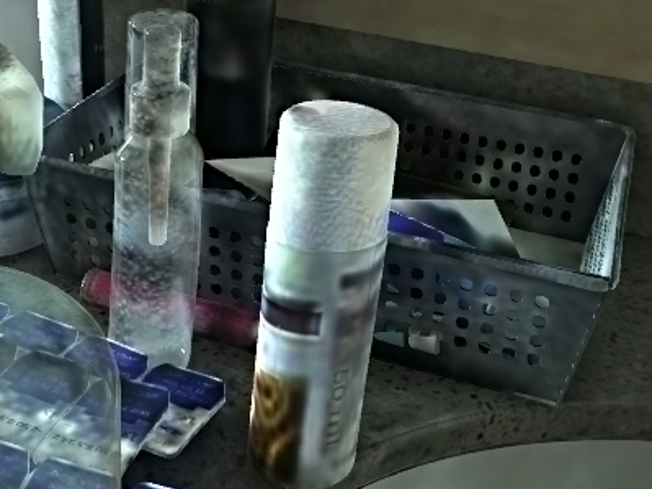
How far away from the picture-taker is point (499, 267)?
370 millimetres

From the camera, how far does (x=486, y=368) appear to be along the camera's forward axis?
0.40m

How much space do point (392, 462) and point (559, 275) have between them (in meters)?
0.09

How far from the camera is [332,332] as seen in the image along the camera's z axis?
319mm

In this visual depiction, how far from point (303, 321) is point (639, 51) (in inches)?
9.42

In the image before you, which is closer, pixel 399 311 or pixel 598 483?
pixel 399 311

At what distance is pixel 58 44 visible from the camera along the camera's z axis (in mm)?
479

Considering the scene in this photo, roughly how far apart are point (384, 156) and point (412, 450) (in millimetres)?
128

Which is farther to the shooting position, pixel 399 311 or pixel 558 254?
pixel 558 254

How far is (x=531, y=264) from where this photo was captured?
36.7 cm

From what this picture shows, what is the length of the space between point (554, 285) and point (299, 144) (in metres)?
0.12

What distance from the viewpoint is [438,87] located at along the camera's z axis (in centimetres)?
52.5

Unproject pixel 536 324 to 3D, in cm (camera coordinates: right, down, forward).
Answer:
(7.6, 2.9, 39.9)

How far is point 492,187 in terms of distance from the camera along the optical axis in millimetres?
539

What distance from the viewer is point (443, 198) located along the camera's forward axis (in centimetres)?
49.8

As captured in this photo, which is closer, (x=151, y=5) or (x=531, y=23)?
(x=531, y=23)

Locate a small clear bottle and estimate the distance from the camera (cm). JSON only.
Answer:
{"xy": [164, 205], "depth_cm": 35.1}

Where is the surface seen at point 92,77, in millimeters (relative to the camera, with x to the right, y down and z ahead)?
(-108, -77, 491)

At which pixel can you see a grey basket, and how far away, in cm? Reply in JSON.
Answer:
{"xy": [567, 277], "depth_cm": 36.4}

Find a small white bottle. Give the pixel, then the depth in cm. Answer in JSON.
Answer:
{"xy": [324, 417], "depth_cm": 33.3}
